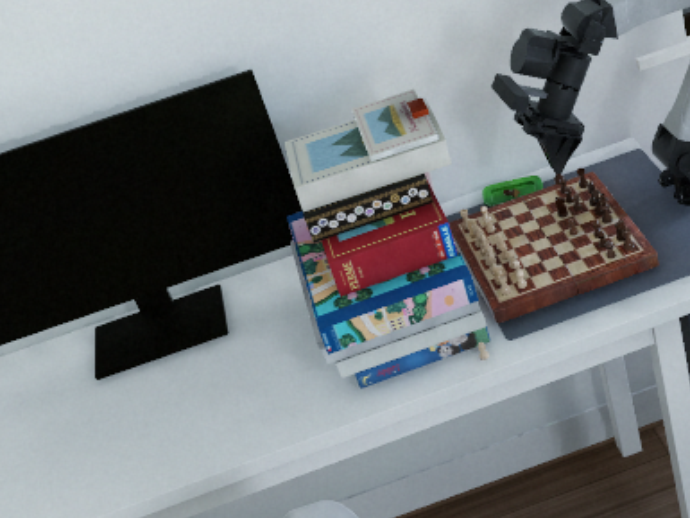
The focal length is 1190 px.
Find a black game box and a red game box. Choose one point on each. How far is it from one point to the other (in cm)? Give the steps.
Black game box: at (405, 198), depth ≈ 182.5 cm
Red game box: at (361, 246), depth ≈ 179.0 cm
Difference across the image ≈ 9.9 cm
Depth difference = 182.5 − 179.0 = 3.5 cm
Total distance = √(difference across the image² + depth difference²) = √(9.9² + 3.5²) = 10.5 cm
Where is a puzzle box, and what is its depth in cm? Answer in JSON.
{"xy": [352, 325], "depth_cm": 176.1}
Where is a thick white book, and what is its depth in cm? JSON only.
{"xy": [328, 178], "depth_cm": 179.2}
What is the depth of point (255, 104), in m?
2.003
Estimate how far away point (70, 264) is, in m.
2.067
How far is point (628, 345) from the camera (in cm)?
191.1
